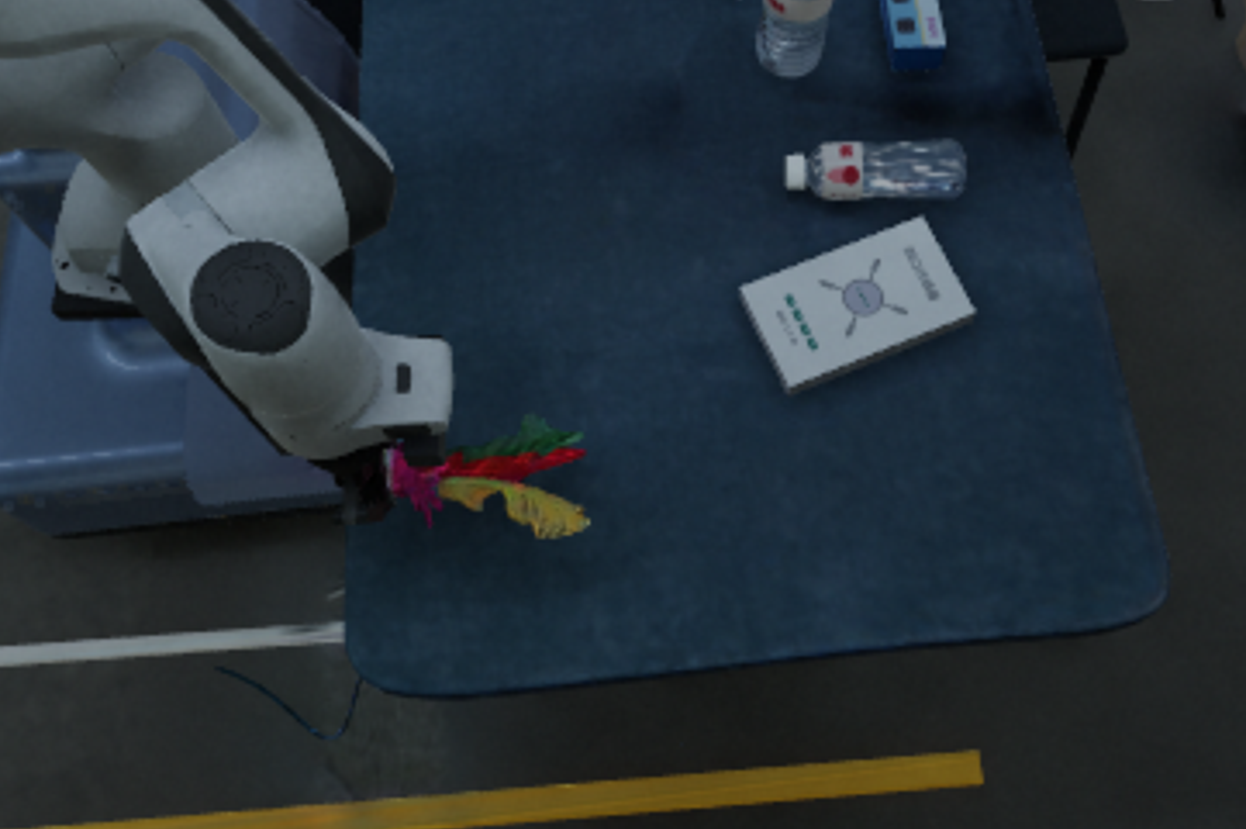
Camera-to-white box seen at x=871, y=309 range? 1267 millimeters
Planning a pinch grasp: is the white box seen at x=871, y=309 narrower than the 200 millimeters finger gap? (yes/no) Yes
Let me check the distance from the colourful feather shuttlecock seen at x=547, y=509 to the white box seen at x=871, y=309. 360 millimeters
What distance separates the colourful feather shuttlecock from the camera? 1085 millimeters
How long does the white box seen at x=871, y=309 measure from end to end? 194 millimeters
